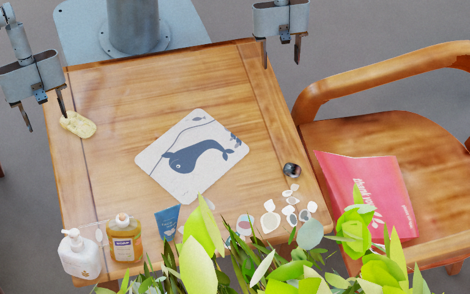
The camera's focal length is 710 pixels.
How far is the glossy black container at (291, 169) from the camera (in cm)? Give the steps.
Real size: about 5.1 cm
Opposite edges: (283, 167), (300, 173)
Apparent size = sqrt((300 - 283)^2 + (173 - 167)^2) = 18 px
Depth = focal length * real size / apparent size = 710 * 5.1 / 18 = 201.2 cm
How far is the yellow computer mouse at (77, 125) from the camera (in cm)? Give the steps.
Real size: about 5.6 cm
Opposite edges: (73, 133), (82, 116)
Apparent size = sqrt((82 - 73)^2 + (133 - 116)^2) = 19 px
Depth = focal length * real size / apparent size = 710 * 5.6 / 19 = 209.3 cm
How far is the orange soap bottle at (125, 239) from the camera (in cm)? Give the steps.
Real size: about 7.7 cm
Opposite edges: (109, 241), (141, 239)
Apparent size = sqrt((141 - 109)^2 + (241 - 239)^2) = 32 px
Depth = focal length * real size / apparent size = 710 * 7.7 / 32 = 170.8 cm
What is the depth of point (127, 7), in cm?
225.6
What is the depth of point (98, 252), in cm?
167.8
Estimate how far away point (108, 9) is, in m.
2.321
